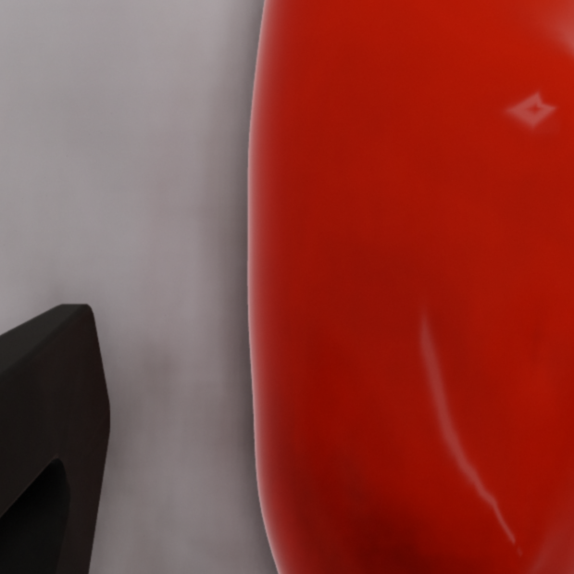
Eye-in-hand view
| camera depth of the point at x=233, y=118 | 14.5 cm |
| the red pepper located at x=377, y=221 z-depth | 9.7 cm |
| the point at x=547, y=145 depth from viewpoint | 9.7 cm |
